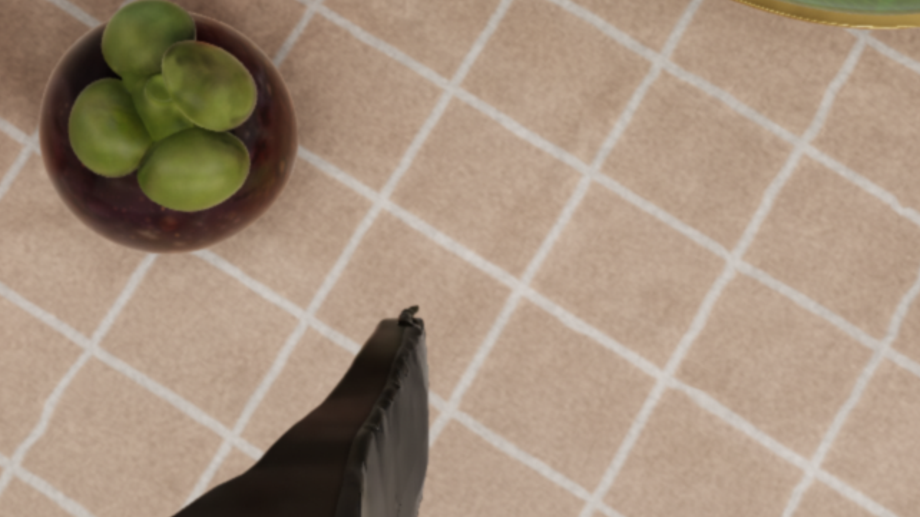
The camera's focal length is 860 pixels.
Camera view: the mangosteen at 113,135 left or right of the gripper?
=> left
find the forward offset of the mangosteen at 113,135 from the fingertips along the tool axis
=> 0.072 meters
